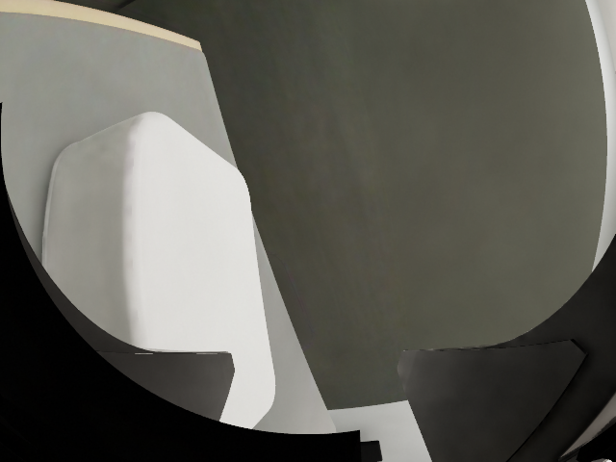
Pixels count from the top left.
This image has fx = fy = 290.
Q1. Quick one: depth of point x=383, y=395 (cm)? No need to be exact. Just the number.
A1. 100

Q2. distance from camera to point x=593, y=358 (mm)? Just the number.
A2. 26

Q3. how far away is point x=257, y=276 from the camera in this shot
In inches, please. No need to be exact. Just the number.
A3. 12

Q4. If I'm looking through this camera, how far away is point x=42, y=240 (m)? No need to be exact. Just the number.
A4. 0.14

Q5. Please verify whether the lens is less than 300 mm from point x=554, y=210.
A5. no

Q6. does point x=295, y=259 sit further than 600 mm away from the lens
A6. yes

